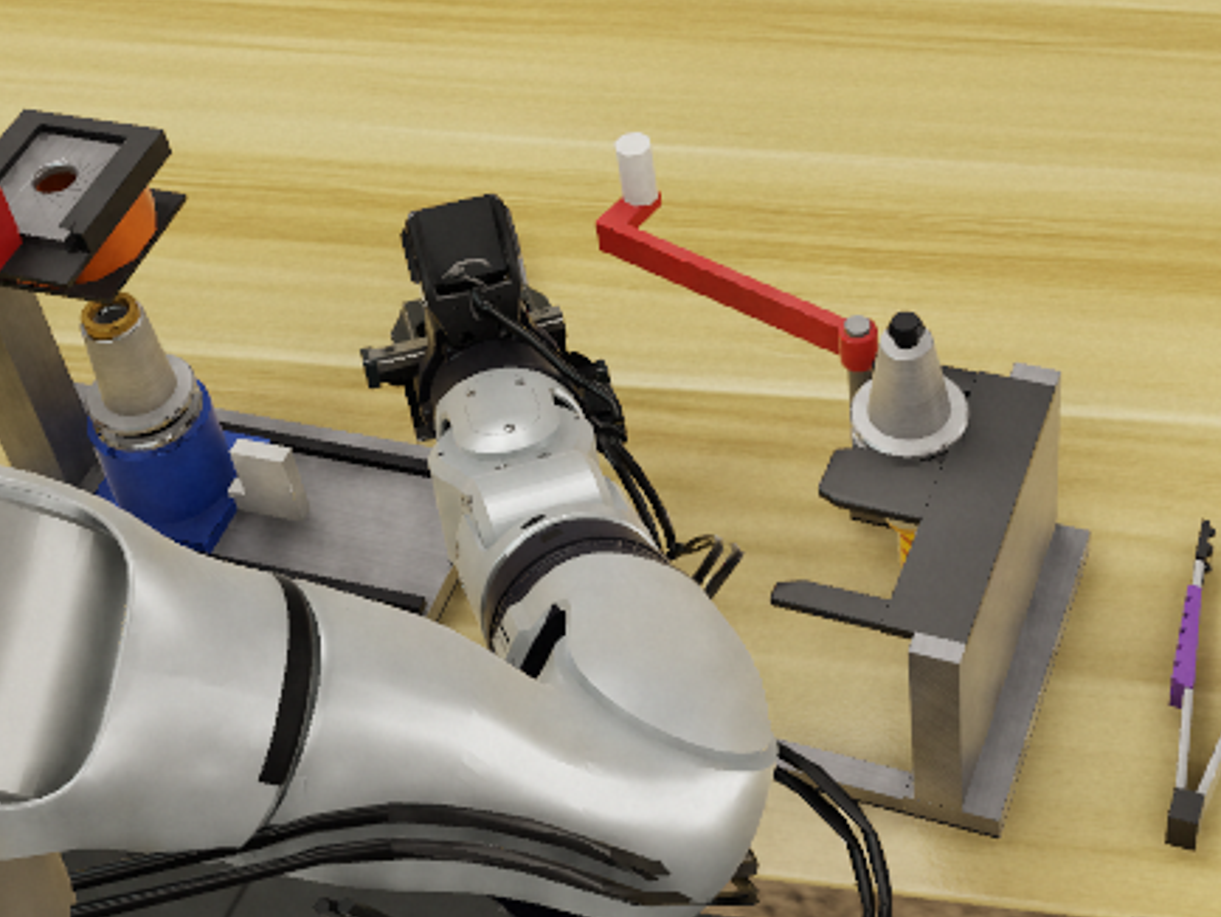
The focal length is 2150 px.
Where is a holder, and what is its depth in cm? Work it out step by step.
Location: (153, 412)
Edges: (87, 388), (177, 354)
Span in the image = √((177 − 87)² + (388 − 354)²) = 96 px
True span ≈ 3.7 cm
Distance = focal length × true span / span in the image = 2150 × 3.7 / 96 = 82.9 cm
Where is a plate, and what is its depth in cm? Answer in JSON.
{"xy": [15, 220], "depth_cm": 77.0}
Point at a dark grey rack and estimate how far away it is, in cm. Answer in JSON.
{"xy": [980, 504], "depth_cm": 75.8}
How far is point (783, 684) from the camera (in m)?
0.830
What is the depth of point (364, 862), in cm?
47.8
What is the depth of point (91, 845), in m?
0.464
